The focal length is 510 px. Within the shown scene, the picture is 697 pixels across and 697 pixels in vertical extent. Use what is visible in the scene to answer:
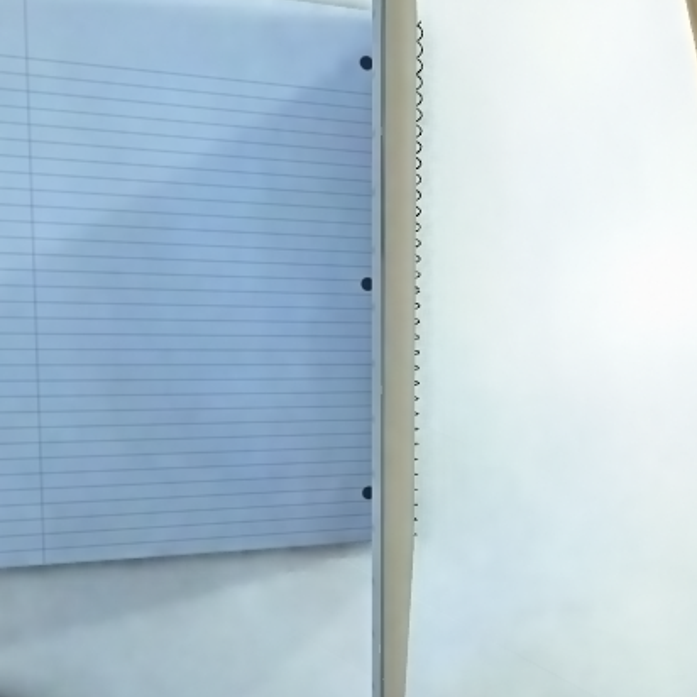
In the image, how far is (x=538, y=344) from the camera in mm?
280

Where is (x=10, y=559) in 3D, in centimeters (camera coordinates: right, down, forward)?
(-15.2, 9.8, 25.0)

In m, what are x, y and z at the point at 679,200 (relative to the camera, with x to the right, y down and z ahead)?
(0.197, -0.087, 0.288)

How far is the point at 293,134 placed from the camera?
0.858 ft

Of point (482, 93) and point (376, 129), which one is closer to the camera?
point (376, 129)

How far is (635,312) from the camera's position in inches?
11.24

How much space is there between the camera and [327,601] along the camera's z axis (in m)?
0.269

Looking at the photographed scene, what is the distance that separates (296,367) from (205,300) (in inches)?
2.11

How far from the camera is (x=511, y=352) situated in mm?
279

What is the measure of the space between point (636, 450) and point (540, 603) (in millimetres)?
106

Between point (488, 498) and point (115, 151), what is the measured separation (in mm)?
254

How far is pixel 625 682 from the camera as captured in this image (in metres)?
0.285

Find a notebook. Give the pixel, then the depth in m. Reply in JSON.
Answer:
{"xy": [159, 175], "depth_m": 0.256}

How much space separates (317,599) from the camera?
0.882 ft

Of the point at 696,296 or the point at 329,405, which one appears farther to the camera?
the point at 696,296

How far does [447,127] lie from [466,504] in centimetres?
20.4

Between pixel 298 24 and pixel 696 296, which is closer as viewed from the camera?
pixel 298 24

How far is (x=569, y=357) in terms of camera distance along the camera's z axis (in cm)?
28.2
